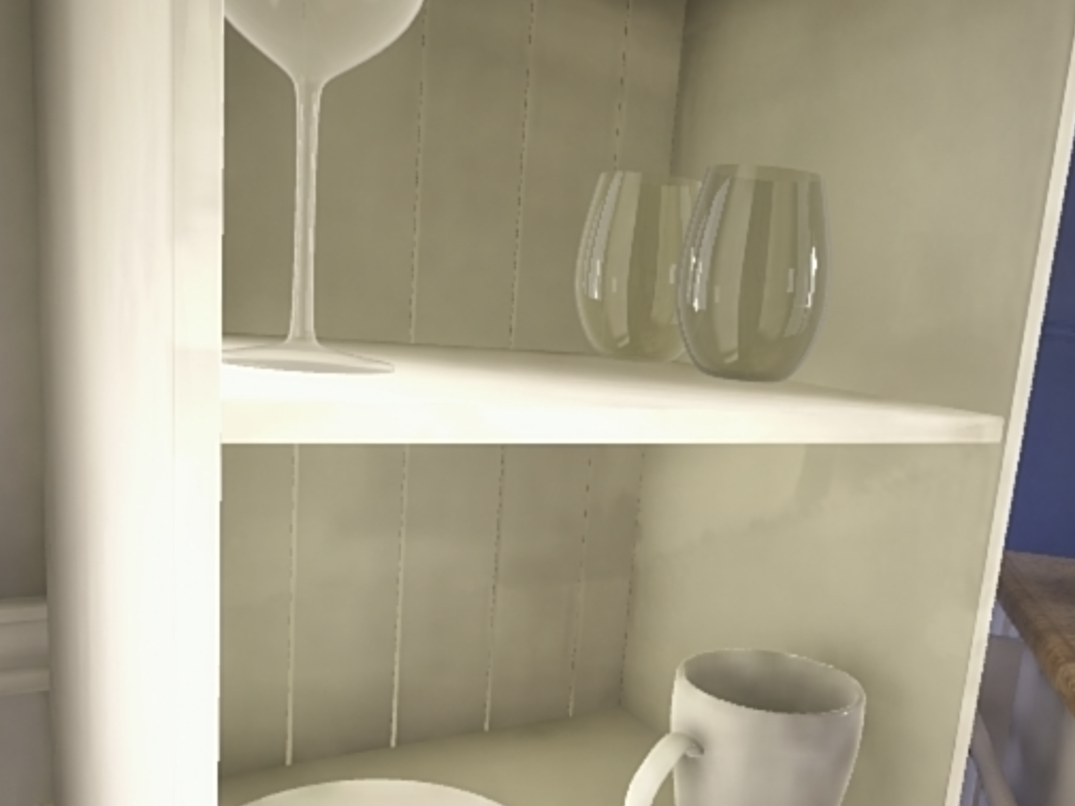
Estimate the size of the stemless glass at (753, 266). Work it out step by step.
True size ≈ 10.5 cm
Opposite edges: (753, 164), (753, 381)
Size in pixels = 381 - 164 = 217 px
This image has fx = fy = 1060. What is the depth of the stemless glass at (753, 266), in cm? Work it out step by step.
Depth = focal length × true size / size in pixels = 1060 × 10.5 / 217 = 51.3 cm
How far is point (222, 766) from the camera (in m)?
0.606
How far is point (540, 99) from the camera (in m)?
0.623
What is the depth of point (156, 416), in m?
0.299
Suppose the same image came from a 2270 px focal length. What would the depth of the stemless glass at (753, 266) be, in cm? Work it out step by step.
Depth = focal length × true size / size in pixels = 2270 × 10.5 / 217 = 109.8 cm
